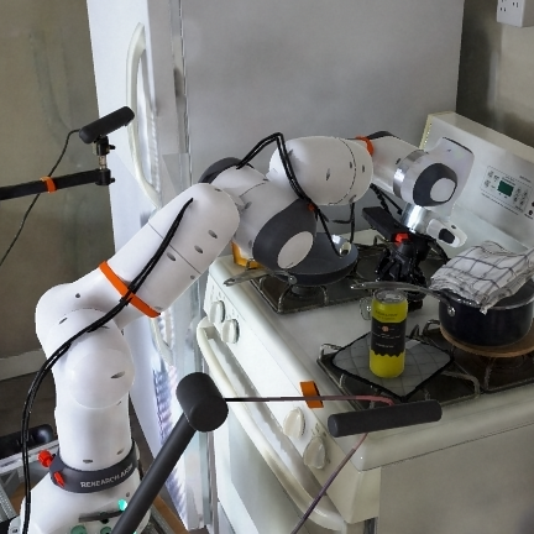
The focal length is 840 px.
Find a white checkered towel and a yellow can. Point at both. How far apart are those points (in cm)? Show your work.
White checkered towel: pixel (496, 272), depth: about 145.0 cm
Yellow can: pixel (389, 356), depth: about 139.6 cm
Difference across the image: about 23.8 cm
Depth difference = 145.0 - 139.6 = 5.4 cm
Total distance = sqrt(difference across the image^2 + depth difference^2) = sqrt(23.8^2 + 5.4^2) = 24.4 cm
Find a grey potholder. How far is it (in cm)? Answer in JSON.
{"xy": [404, 385], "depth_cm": 140.1}
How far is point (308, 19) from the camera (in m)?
1.814
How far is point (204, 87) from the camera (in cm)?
179.8
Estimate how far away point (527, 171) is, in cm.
166.8
